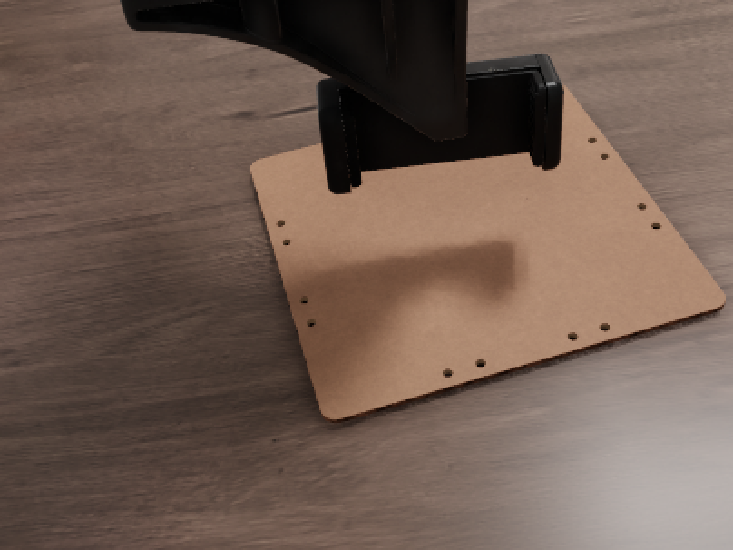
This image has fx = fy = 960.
Question: Which is nearer to the camera, would you say: pixel [322, 91] or pixel [470, 200]?
Answer: Closer: pixel [322, 91]

Question: Given 6 inches, is the black bracket at [516, 118] nearer the camera than that? (Y/N)
Answer: N.

Question: How far back from the lens is pixel [8, 507]?
Answer: Pixel [8, 507] sits about 12.5 inches away.

